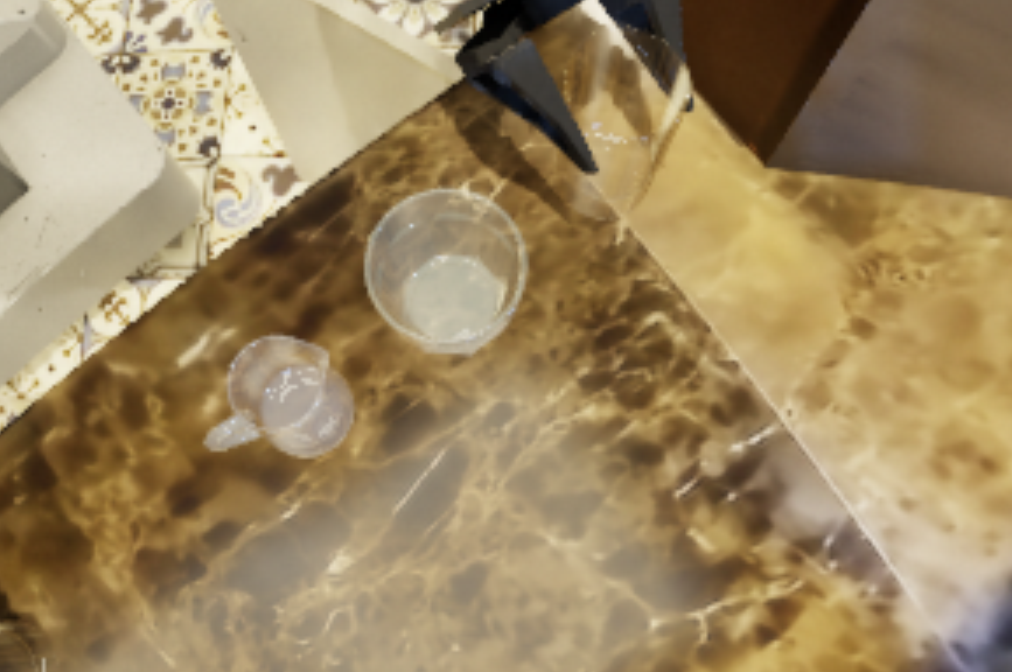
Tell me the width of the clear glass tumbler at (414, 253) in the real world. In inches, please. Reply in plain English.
Maybe 3.2 inches.
